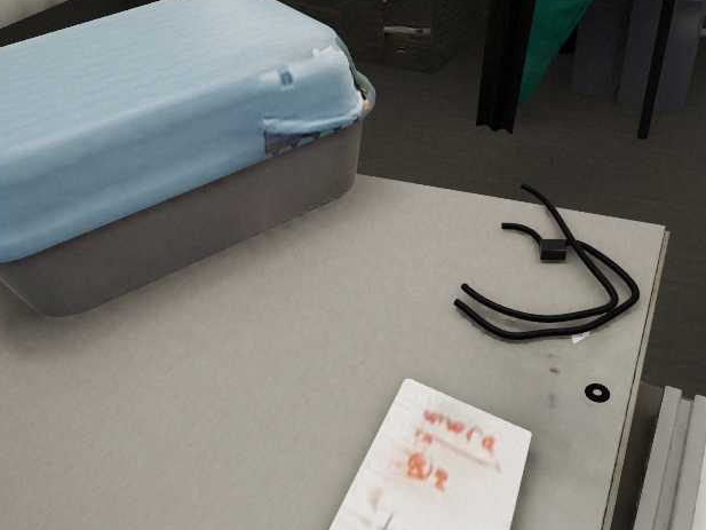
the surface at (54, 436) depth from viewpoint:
44cm.
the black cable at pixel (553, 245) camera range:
51cm.
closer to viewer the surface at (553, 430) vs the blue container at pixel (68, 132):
The surface at (553, 430).
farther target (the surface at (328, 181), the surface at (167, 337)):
The surface at (328, 181).
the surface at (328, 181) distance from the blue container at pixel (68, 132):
23cm.
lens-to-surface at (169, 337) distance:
50cm.
